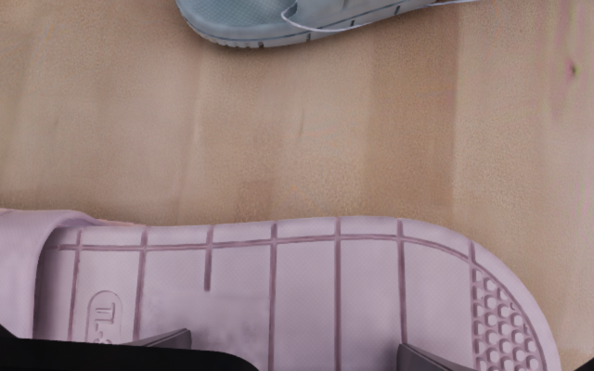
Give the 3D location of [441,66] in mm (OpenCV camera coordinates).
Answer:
(80, -66, 241)

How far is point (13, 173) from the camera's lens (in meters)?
0.226

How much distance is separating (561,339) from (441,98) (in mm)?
139

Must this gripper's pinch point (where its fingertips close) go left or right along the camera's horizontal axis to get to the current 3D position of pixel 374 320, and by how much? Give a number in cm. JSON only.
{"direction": "right", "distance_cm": 2.9}

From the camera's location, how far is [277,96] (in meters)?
0.236

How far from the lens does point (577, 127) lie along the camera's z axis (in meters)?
0.237

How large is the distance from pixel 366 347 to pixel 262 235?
5.5 cm

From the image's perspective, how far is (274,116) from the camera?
23.4 cm

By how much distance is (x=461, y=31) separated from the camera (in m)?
0.244

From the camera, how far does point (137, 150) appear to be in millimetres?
229

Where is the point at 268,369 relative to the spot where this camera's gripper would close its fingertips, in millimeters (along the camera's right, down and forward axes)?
(-9, 9, 0)

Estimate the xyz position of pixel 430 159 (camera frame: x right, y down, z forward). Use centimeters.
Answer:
(7.2, -1.4, 23.2)

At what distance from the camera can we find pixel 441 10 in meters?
0.246

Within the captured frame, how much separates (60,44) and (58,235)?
12.7cm

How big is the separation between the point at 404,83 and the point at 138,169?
151 mm

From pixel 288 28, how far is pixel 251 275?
0.421ft

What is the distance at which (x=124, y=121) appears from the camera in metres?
0.232

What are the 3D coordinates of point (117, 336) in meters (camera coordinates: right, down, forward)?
(-0.066, 0.055, 0.158)

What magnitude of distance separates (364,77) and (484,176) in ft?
0.275

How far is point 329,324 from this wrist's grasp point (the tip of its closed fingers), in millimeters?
15

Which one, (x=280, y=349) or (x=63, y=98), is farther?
(x=63, y=98)

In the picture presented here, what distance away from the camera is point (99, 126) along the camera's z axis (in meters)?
0.231

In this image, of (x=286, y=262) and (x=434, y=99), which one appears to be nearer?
(x=286, y=262)

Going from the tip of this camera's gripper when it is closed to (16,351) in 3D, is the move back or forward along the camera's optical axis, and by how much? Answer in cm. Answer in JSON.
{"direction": "back", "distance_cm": 11.7}

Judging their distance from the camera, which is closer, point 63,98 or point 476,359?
point 476,359
